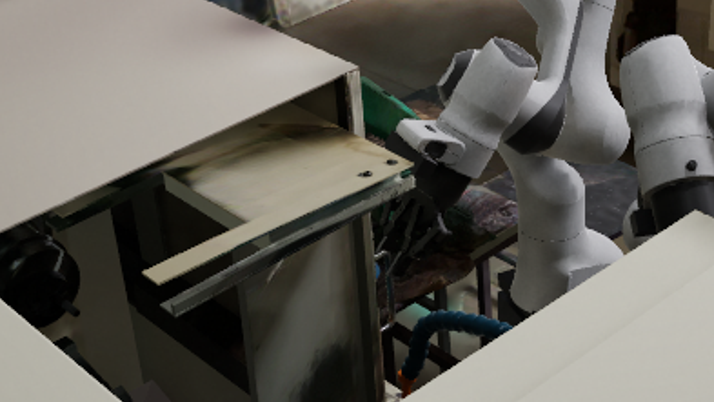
the depth at the spot at (333, 119)?
(A) 0.28m (B) 1.73m (C) 0.52m (D) 0.95m
B
Estimate the depth separation of the spot at (160, 44) relative to the spot at (582, 357).
(A) 0.64m (B) 1.03m (C) 0.40m
A
between the spot at (31, 179) and the spot at (529, 8) which is further from camera
(A) the spot at (31, 179) (B) the spot at (529, 8)
B
Estimate how far from the lens the spot at (680, 271) is.
(A) 1.26m (B) 13.43m (C) 2.78m (D) 6.11m
A
The spot at (17, 77) closer than 3.4m to the lens?
(A) No (B) Yes
B
Compute the norm of the vector from the spot at (31, 179) to the spot at (333, 119).
(A) 0.05m (B) 0.20m (C) 0.10m (D) 0.41m
D
